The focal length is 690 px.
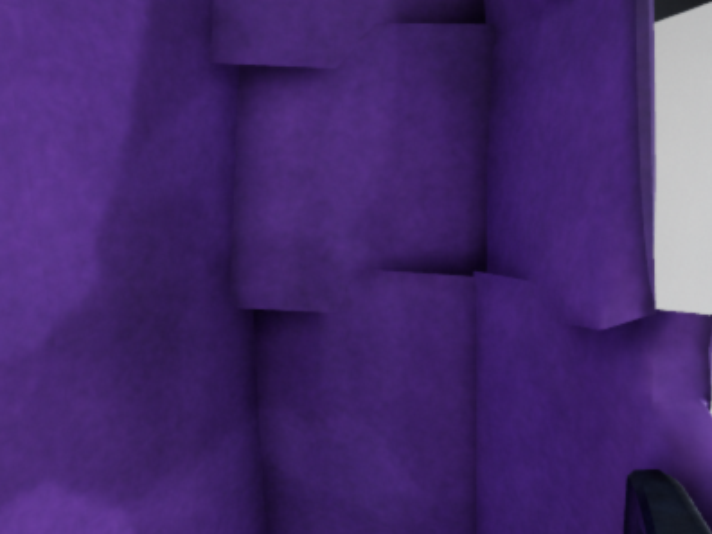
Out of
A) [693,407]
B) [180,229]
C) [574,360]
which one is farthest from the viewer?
[180,229]

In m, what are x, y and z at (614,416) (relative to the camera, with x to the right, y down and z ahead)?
(0.051, 0.029, 0.130)

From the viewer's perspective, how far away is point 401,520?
8.41 inches

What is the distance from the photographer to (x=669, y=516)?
0.300ft

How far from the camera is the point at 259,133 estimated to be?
0.217 metres

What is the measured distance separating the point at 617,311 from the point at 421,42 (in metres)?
0.115

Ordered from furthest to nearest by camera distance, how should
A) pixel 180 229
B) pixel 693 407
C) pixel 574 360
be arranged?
1. pixel 180 229
2. pixel 574 360
3. pixel 693 407

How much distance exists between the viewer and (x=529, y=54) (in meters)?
0.179

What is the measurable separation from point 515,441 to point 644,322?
0.064 metres

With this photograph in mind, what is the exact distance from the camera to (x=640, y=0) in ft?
0.436

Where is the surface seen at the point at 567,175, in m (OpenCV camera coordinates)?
(0.048, -0.021, 0.155)

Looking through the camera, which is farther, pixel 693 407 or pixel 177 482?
pixel 177 482

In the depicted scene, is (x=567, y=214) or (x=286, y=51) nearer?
(x=567, y=214)

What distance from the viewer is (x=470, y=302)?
19.2cm

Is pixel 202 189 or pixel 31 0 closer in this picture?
pixel 31 0

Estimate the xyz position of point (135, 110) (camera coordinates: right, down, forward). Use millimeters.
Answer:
(-53, -38, 186)

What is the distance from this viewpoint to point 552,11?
0.548 ft

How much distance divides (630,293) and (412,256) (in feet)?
0.299

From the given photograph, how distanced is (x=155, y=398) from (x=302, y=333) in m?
0.048

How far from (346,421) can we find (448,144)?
3.57 inches

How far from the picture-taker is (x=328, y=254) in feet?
0.697

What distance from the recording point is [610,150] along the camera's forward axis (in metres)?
0.138

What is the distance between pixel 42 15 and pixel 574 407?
0.469ft
